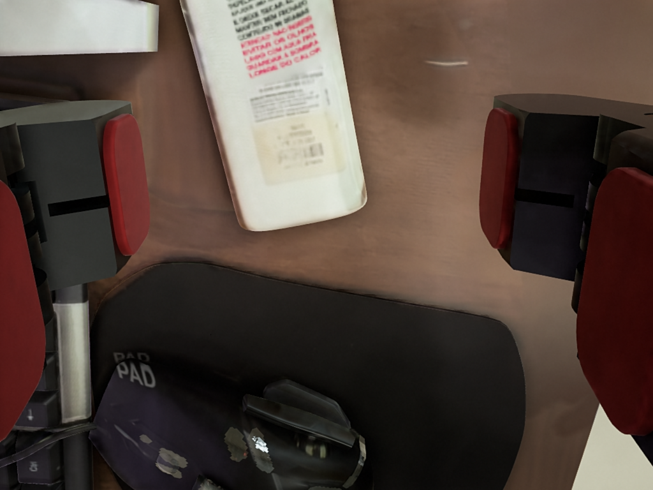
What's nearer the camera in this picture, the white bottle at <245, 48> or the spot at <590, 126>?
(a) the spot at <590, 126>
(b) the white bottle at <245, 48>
a
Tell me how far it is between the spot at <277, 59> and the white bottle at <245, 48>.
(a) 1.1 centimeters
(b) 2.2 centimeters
a
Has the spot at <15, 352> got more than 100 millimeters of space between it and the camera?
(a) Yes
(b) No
b
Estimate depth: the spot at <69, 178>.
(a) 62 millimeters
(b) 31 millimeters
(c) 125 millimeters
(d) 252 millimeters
c
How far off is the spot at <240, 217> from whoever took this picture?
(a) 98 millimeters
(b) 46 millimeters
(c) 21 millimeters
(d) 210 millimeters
d
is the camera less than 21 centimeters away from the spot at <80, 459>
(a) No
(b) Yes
a
